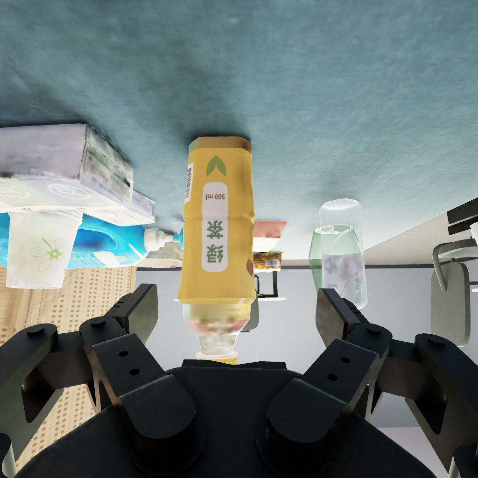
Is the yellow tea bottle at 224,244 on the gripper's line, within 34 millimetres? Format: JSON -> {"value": true}
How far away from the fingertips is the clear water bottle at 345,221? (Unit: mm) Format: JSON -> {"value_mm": 272}
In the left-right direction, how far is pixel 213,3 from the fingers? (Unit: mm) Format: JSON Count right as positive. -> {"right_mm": -12}
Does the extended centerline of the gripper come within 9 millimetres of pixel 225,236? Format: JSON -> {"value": false}
